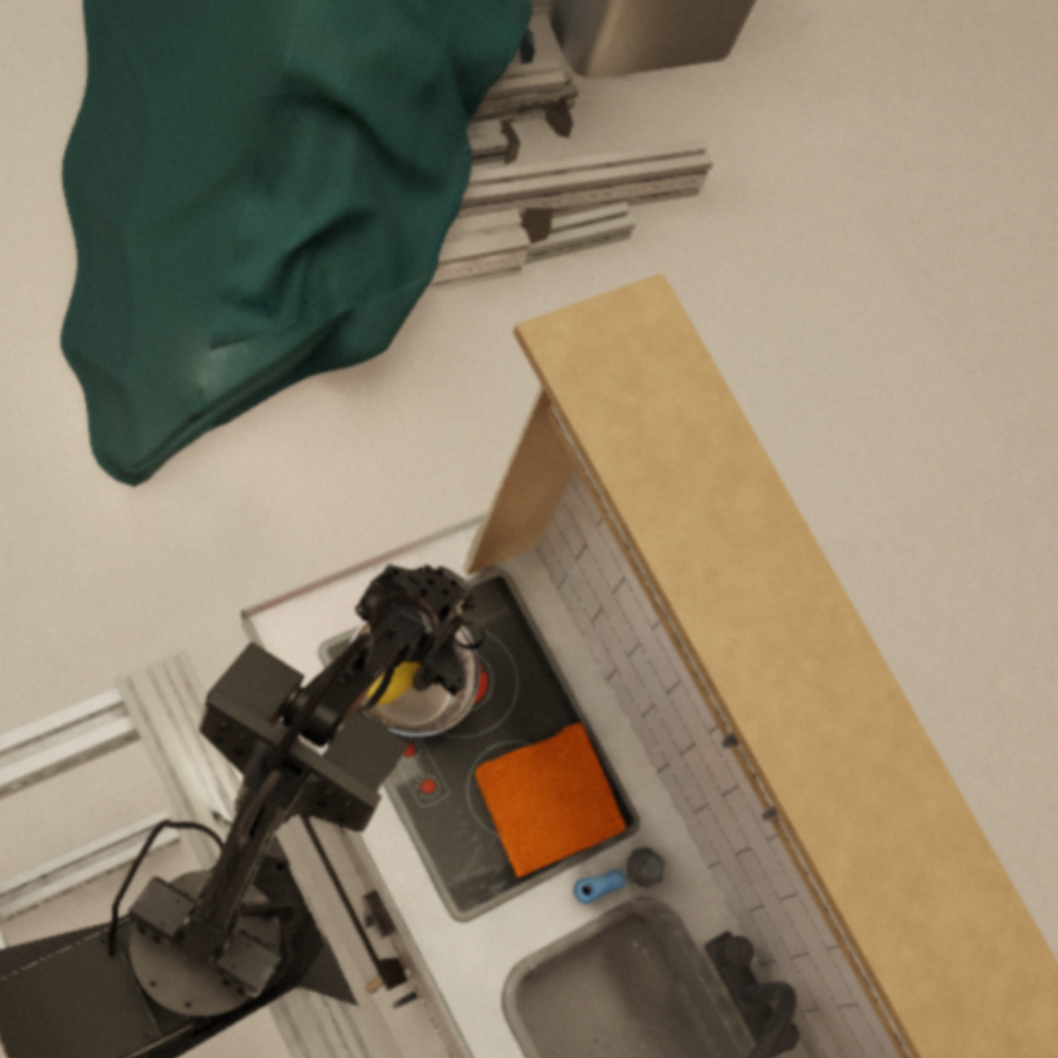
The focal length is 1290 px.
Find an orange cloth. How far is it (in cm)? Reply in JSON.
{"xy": [553, 778], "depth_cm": 115.4}
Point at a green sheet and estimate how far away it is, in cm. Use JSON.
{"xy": [185, 188], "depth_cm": 167.7}
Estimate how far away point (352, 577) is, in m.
1.17
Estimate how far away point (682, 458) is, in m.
0.80
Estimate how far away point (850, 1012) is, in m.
1.04
